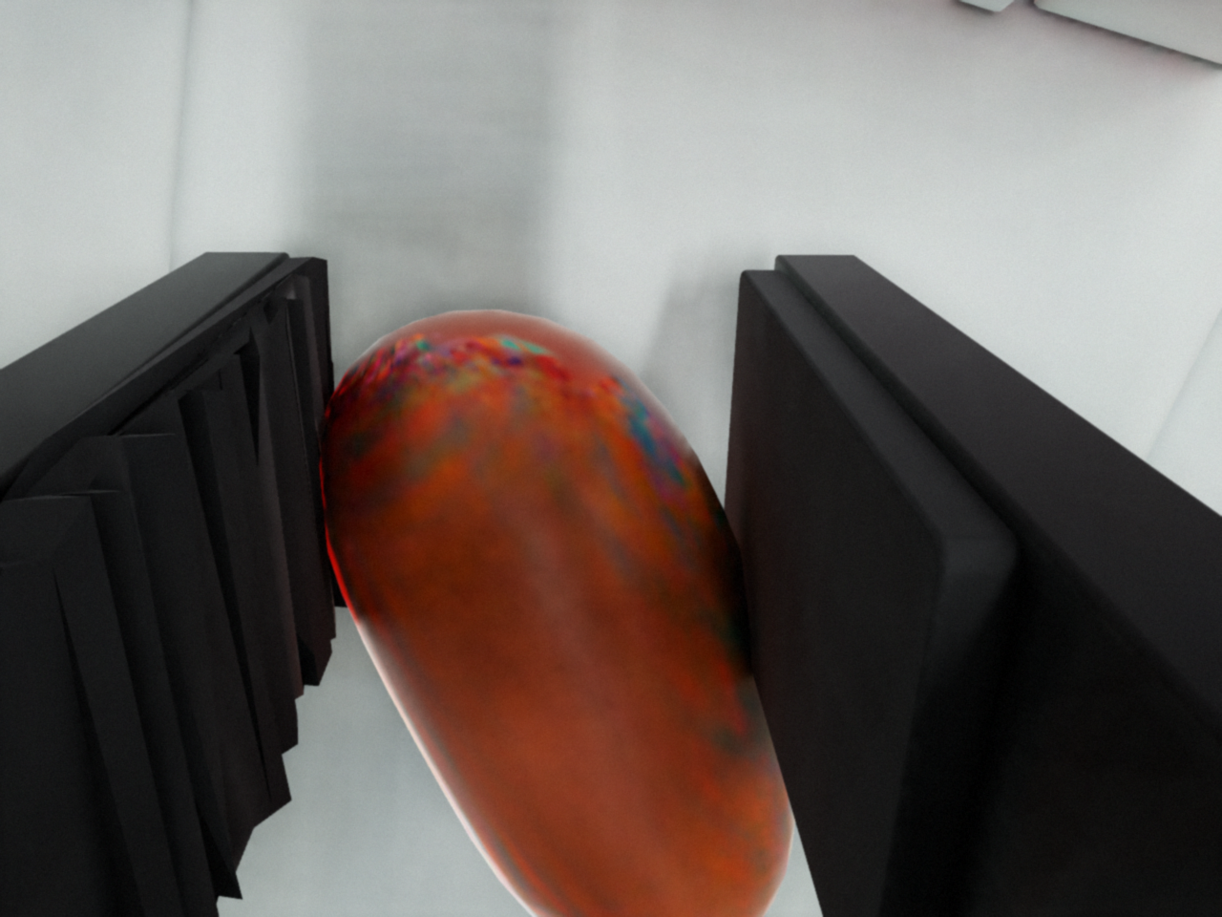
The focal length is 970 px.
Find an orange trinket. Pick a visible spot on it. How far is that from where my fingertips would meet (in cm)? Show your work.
Where the fingertips would meet: pixel (537, 425), depth ≈ 8.1 cm
Orange trinket: pixel (500, 461), depth ≈ 6.5 cm
Ahead = object depth − fingertip depth = 6.5 − 8.1 = -1.6 cm
Right of the fingertips ≈ -0.1 cm
Down from the fingertips ≈ 0.3 cm
Total distance = √(ahead² + right² + down²) = √((-1.6)² + (-0.1)² + 0.3²) = 1.6 cm
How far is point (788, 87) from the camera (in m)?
0.098
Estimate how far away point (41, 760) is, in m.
0.036
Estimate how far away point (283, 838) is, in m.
0.126
